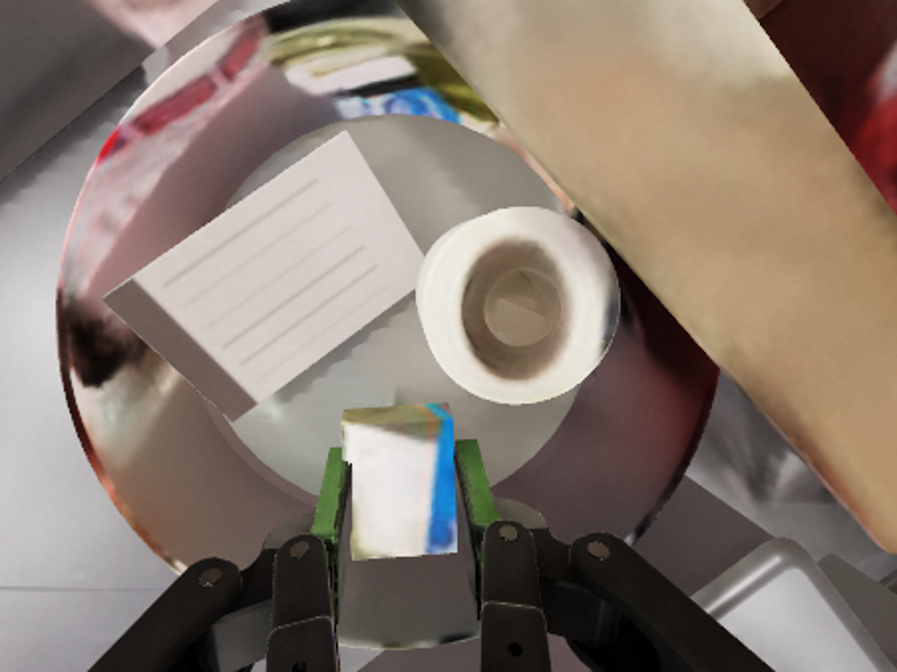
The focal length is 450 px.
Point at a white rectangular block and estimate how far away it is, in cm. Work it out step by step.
Location: (315, 267)
Endpoints: (165, 361), (392, 204)
Size in pixels = √((392 − 165)² + (361 − 204)²) = 276 px
Actual size ≈ 9.3 cm
Distance = focal length × actual size ÷ size in pixels = 450 × 9.3 ÷ 276 = 15.2 cm
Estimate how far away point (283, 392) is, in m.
0.185
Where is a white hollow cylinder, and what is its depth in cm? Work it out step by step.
Location: (500, 273)
Endpoints: (426, 336), (616, 273)
Size in pixels = √((616 − 426)² + (336 − 273)²) = 200 px
Actual size ≈ 5.7 cm
Distance = focal length × actual size ÷ size in pixels = 450 × 5.7 ÷ 200 = 12.8 cm
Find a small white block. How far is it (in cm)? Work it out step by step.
Location: (392, 482)
Endpoints: (395, 405), (405, 556)
Size in pixels = √((405 − 395)² + (556 − 405)²) = 151 px
Actual size ≈ 5.0 cm
Distance = focal length × actual size ÷ size in pixels = 450 × 5.0 ÷ 151 = 14.9 cm
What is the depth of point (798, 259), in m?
0.102
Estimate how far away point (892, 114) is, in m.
0.133
